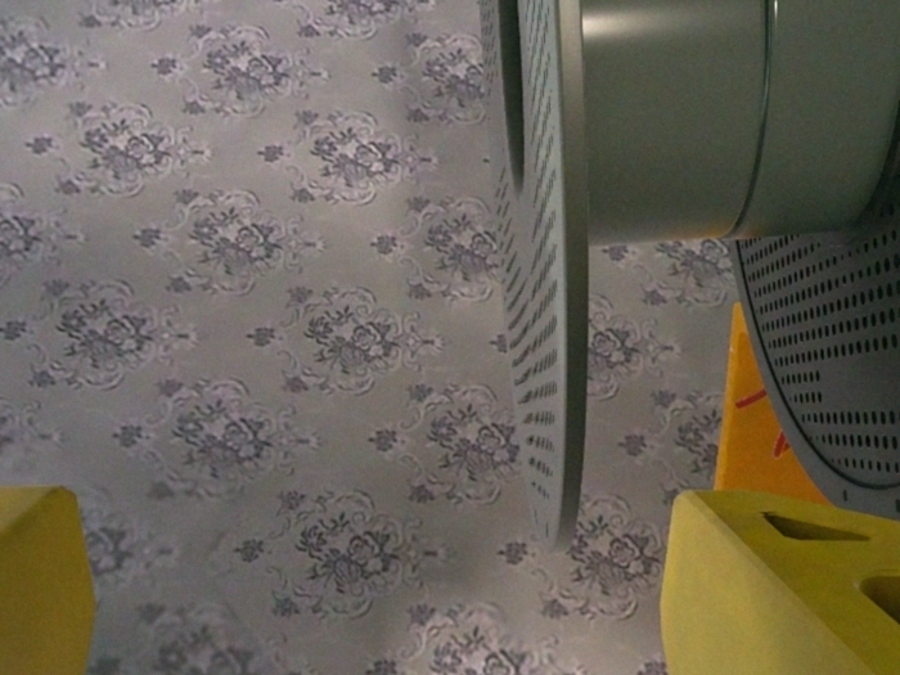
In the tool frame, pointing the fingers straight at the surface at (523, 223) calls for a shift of 2.5 cm right and 3.5 cm down.
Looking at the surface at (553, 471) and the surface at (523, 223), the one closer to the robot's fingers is the surface at (553, 471).
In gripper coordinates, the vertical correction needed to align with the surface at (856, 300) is 4.7 cm down.
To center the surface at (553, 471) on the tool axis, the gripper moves 2.6 cm right and 5.4 cm down.
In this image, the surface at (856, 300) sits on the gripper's right.
